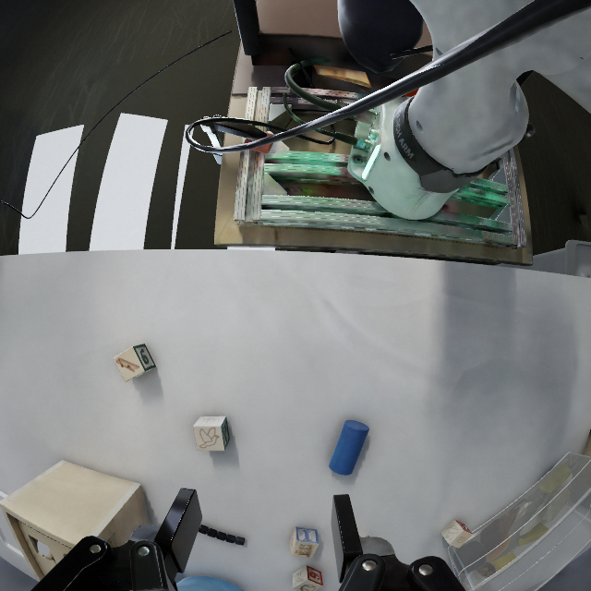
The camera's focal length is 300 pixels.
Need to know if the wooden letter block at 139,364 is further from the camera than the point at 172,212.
nope

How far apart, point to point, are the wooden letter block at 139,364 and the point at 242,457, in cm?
15 cm

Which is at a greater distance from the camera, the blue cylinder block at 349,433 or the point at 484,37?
the blue cylinder block at 349,433

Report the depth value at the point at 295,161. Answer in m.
0.42 m

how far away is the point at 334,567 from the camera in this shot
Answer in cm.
30 cm

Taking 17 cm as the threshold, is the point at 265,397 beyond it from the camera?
yep

